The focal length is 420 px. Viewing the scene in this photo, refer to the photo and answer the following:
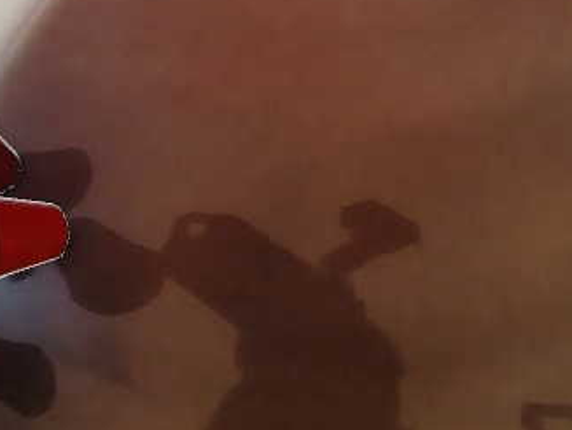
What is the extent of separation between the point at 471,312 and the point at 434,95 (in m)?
0.21

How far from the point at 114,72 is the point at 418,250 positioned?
375 mm

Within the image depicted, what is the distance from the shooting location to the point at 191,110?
402 mm

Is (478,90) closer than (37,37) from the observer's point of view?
Yes

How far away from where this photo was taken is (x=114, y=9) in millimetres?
468

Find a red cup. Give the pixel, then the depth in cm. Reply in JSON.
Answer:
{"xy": [25, 238], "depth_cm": 29.7}

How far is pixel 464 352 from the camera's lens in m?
0.31

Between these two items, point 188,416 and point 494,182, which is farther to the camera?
point 494,182

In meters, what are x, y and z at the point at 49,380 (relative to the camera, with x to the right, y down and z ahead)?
(-0.216, 0.162, 0.328)

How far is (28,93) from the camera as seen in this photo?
43.8cm

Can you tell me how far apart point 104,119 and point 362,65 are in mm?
280

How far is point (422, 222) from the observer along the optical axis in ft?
1.13

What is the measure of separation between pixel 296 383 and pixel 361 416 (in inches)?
2.30

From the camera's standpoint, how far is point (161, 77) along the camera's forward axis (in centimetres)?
42.0

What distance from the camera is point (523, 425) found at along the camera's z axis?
11.09 inches

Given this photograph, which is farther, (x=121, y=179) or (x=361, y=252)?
(x=121, y=179)

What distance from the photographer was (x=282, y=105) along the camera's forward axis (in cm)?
39.4

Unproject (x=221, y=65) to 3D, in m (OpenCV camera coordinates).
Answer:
(-0.068, -0.158, 0.417)
